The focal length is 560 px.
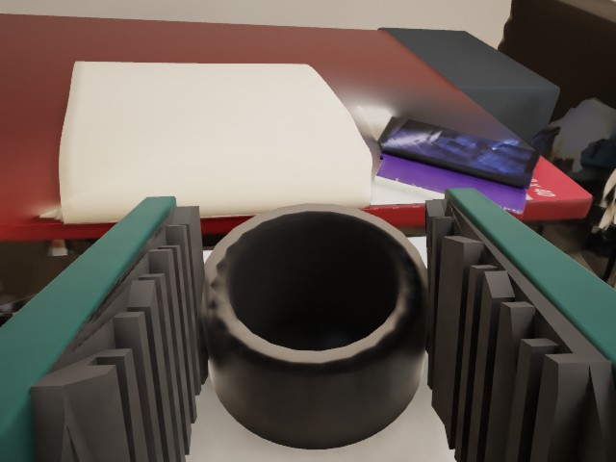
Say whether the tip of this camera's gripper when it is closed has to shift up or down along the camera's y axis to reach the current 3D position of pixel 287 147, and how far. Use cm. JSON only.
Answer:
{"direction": "up", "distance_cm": 11.6}

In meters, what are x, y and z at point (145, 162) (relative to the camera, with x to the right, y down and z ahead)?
(-0.194, -0.082, 0.676)

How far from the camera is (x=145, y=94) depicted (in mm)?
813

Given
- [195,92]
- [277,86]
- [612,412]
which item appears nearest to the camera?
[612,412]

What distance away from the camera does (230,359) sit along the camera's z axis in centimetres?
7.1

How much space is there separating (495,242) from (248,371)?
0.033 m

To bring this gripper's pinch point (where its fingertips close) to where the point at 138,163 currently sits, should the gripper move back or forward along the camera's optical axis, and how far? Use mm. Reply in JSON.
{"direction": "forward", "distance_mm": 592}

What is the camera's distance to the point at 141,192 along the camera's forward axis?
26.23 inches

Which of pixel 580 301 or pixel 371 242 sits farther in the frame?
pixel 371 242

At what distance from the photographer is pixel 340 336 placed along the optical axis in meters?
0.100

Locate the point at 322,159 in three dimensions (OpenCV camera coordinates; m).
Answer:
(0.020, -0.094, 0.740)

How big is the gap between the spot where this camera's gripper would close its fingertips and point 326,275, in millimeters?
16

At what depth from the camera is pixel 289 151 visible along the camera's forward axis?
737mm

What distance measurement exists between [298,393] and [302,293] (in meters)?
0.031

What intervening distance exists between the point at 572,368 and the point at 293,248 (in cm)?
5.8

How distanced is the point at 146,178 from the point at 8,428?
66.4cm

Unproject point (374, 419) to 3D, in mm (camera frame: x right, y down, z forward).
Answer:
(9, 25, 76)

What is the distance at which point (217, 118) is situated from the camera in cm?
77.4

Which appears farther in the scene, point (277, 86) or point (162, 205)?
point (277, 86)

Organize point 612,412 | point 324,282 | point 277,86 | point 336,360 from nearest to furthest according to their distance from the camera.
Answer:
point 612,412 < point 336,360 < point 324,282 < point 277,86

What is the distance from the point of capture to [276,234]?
0.087 m

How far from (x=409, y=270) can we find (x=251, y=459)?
0.034m

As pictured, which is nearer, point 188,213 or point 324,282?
point 188,213

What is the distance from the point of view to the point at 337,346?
9.9 centimetres

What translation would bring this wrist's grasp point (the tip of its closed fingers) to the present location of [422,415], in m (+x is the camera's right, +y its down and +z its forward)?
(0.016, 0.020, 0.001)

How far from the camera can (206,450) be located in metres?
0.079

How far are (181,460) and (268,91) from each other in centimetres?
85.3
